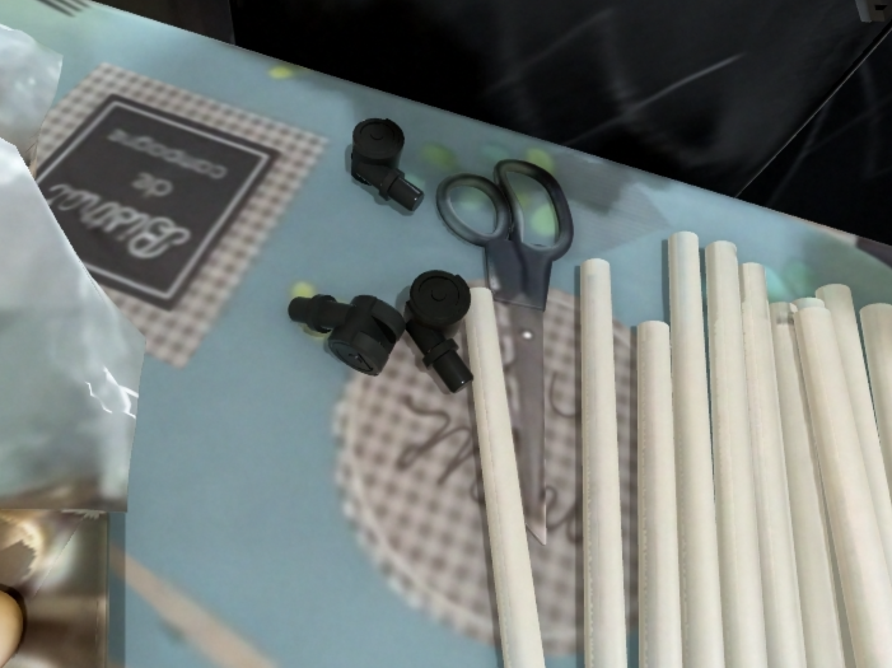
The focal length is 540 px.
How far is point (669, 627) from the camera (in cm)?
21.0
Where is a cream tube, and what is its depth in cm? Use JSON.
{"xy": [877, 620], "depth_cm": 20.4}
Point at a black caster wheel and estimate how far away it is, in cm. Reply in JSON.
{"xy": [364, 334], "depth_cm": 24.7}
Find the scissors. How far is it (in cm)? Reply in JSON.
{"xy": [521, 266], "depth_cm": 29.4}
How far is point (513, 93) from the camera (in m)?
0.381
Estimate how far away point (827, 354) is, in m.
0.258
